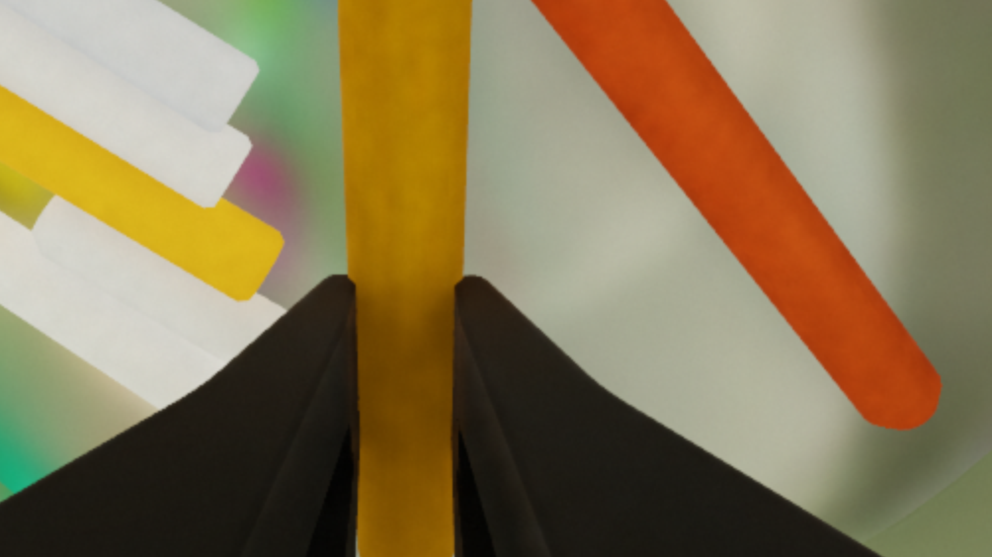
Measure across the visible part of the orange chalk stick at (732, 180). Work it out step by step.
Real size ≈ 1.0 cm
Edges: (697, 207), (774, 150)
Apparent size = √((774 − 697)² + (207 − 150)²) = 96 px
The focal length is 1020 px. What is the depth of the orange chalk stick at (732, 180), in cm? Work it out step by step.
Depth = focal length × real size / apparent size = 1020 × 1.0 / 96 = 10.6 cm
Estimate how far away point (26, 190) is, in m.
0.124
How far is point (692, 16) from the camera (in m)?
0.113
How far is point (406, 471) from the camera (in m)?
0.097
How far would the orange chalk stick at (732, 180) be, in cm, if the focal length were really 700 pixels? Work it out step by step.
Depth = focal length × real size / apparent size = 700 × 1.0 / 96 = 7.3 cm
